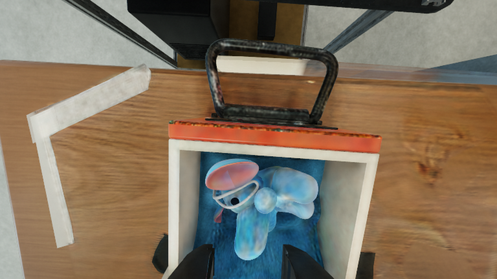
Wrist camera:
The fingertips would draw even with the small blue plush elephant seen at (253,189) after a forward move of 0.018 meters.
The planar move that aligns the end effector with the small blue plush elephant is 0.003 meters to the right and 0.028 meters up.
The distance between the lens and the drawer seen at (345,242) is 0.104 meters.
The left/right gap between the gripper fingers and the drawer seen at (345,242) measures 0.059 meters to the right.
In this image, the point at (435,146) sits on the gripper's right.
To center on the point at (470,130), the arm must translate right.
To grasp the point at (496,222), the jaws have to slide right.
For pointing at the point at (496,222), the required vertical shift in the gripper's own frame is down.
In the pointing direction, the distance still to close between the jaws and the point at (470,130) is 0.086 meters.
